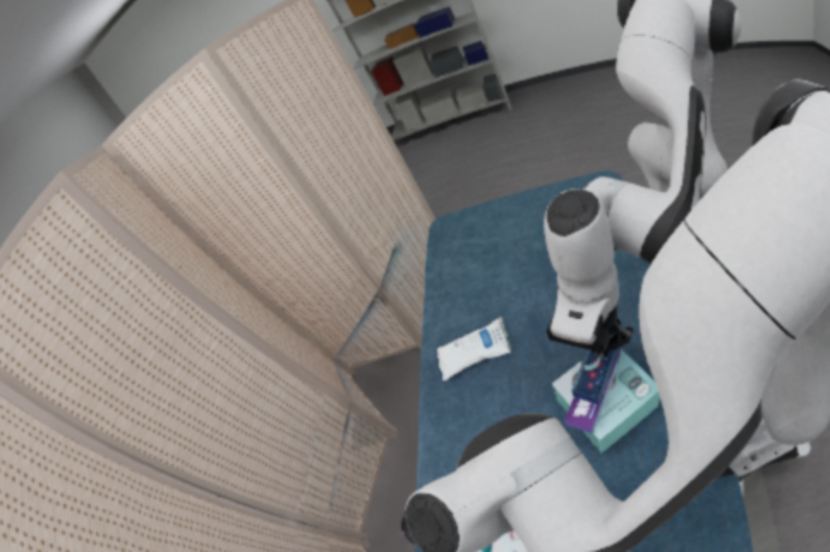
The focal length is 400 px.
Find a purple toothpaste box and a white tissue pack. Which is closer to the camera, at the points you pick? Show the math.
Purple toothpaste box: at (582, 408), depth ≈ 72.8 cm
White tissue pack: at (453, 362), depth ≈ 104.0 cm
Depths: 72.8 < 104.0
Answer: purple toothpaste box
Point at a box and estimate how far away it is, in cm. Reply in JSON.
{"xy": [633, 407], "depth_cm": 72.9}
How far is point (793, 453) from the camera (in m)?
0.606
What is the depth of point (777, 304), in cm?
17.0
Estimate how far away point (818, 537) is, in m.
0.924
